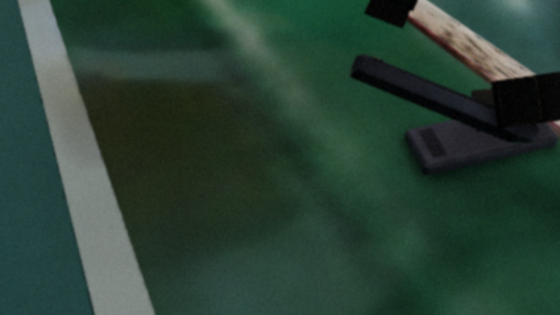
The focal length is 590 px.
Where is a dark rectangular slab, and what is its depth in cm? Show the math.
Location: (365, 69)
Edges: (353, 63), (536, 138)
Size in pixels = √((536 - 353)² + (138 - 63)²) = 198 px
Actual size ≈ 11.2 cm
Depth = focal length · actual size / size in pixels = 590 · 11.2 / 198 = 33.4 cm
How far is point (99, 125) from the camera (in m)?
0.58
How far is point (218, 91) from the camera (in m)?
0.59
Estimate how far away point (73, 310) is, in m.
0.42
